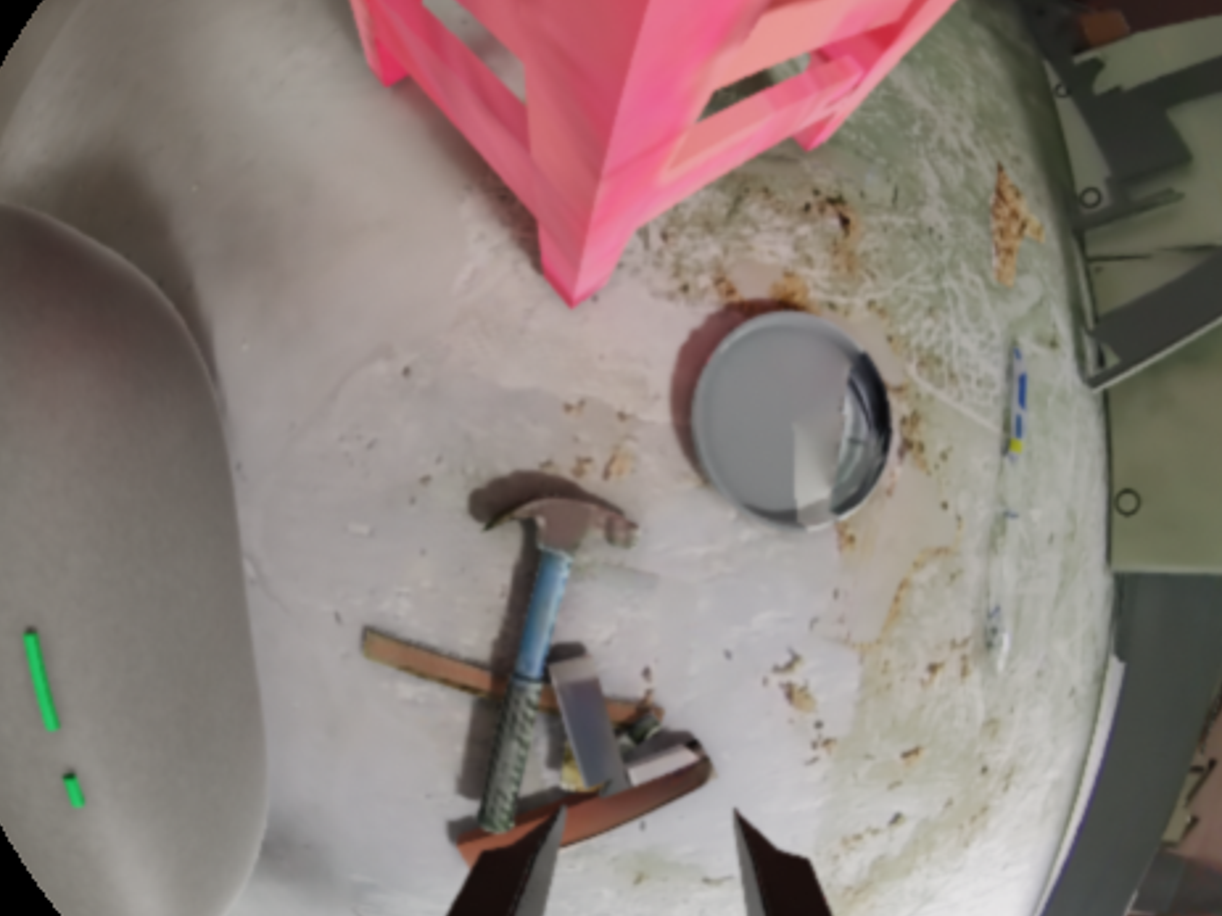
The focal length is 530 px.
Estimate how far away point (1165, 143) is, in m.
0.407
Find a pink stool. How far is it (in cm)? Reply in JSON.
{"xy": [589, 146], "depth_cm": 19.5}
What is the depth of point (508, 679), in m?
0.354
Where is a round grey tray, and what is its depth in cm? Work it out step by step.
Pixel: (830, 405)
Endpoints: (718, 347), (867, 497)
Size in pixels = √((867 - 718)² + (497 - 347)²) = 211 px
Physical size ≈ 17.5 cm
Distance = focal length · physical size / size in pixels = 530 · 17.5 / 211 = 44.0 cm
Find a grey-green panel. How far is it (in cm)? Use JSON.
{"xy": [1191, 225], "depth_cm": 40.5}
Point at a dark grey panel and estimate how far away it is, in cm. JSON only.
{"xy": [1138, 769], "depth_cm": 46.6}
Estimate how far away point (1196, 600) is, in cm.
45.7
